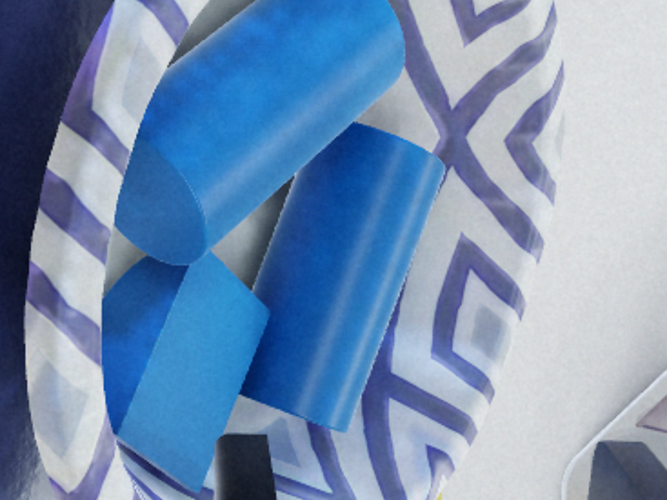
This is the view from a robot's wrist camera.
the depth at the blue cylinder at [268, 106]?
~223mm.
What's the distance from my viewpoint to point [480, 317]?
~297mm.
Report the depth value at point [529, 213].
~294mm.
